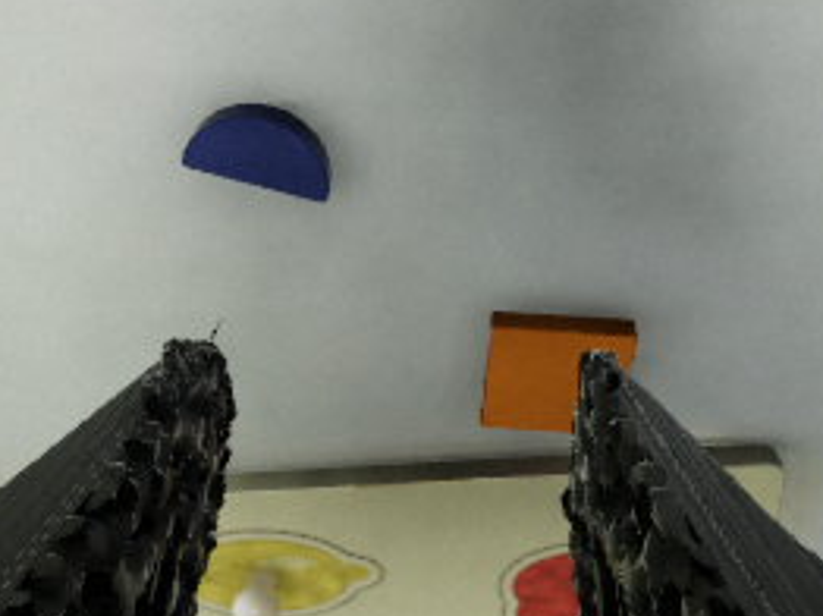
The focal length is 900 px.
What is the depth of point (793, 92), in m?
0.134
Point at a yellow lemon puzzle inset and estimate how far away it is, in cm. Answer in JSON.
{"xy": [271, 561], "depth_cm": 20.1}
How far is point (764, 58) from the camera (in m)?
0.131
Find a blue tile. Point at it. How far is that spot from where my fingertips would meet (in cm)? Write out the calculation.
Where the fingertips would meet: pixel (398, 392), depth: about 10.1 cm
Blue tile: pixel (274, 139), depth: about 13.8 cm
Ahead = object depth - fingertip depth = 13.8 - 10.1 = 3.7 cm
Right of the fingertips: about -2.0 cm
Down from the fingertips: about -3.3 cm
Total distance = sqrt(ahead^2 + right^2 + down^2) = sqrt(3.7^2 + (-2.0)^2 + (-3.3)^2) = 5.3 cm
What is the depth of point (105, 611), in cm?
6.7
